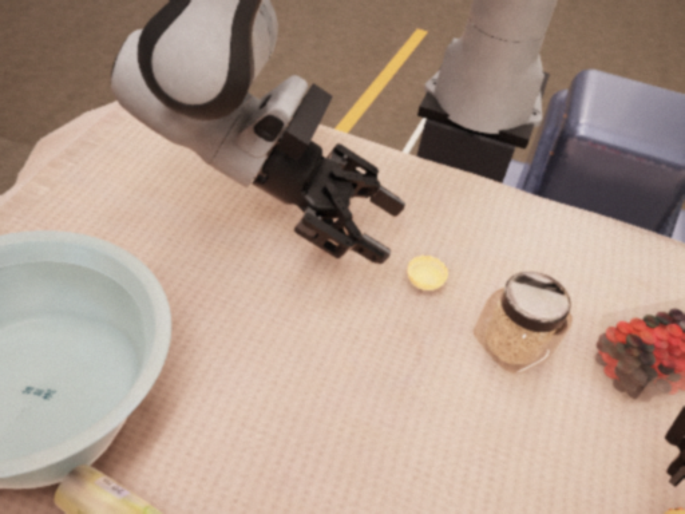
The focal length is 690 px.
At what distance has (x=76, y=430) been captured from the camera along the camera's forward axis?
2.074 feet

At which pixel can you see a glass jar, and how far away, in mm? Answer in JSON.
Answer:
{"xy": [495, 328], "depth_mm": 714}

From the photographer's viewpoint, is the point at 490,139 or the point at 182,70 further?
the point at 490,139

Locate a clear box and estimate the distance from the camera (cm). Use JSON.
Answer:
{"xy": [642, 398], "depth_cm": 70.4}

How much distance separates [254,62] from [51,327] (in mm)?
346

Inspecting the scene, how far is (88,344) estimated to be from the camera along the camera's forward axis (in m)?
0.70

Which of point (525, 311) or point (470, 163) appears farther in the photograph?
point (470, 163)

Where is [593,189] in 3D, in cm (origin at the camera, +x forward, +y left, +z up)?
(107.5, -39.4, 10.6)

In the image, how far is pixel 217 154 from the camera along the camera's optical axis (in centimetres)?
70.2

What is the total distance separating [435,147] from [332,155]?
1.055 feet

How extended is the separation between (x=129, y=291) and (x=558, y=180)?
0.71 meters

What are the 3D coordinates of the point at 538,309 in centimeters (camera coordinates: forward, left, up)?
(68.2, -19.5, -5.3)

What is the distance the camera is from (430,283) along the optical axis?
809mm

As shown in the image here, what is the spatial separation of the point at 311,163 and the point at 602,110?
1.856 feet

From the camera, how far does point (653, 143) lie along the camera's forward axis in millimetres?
1012

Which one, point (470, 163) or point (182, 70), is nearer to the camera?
point (182, 70)

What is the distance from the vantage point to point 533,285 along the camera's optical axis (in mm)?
703

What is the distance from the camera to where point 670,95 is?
1.11 metres

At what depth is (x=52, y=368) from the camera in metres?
0.67
